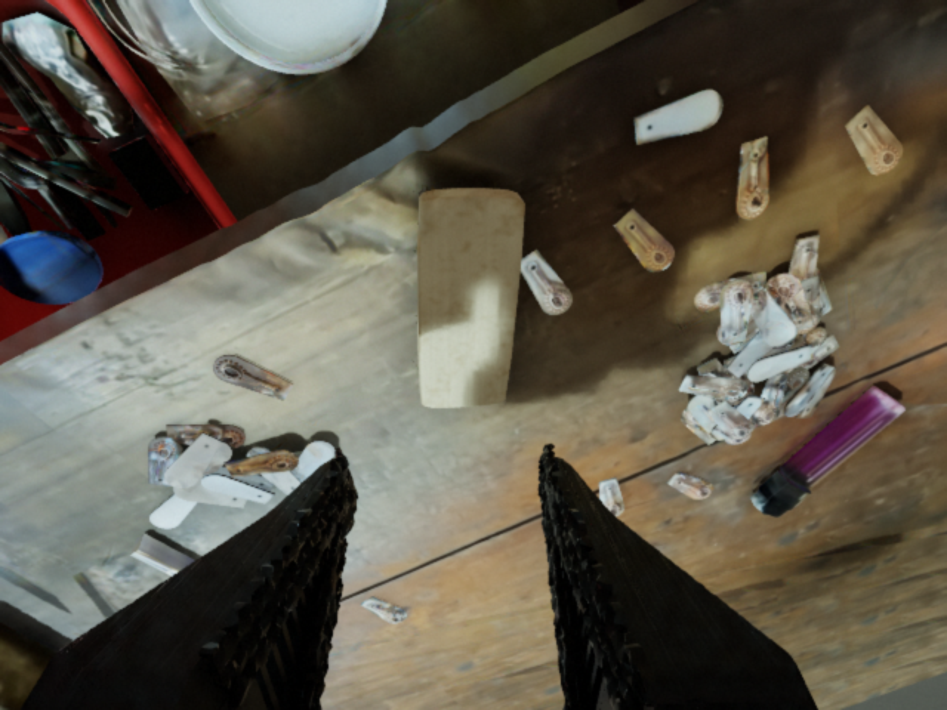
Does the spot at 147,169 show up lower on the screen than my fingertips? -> No
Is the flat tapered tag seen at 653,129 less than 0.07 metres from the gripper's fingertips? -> No
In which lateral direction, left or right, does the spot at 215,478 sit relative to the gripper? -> left
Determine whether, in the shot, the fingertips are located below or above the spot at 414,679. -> Above
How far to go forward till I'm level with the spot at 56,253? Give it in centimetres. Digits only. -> 21.1
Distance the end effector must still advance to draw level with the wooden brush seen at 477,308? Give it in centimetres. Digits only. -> 5.2
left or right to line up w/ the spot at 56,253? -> left
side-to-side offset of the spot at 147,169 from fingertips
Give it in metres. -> 0.174 to the left
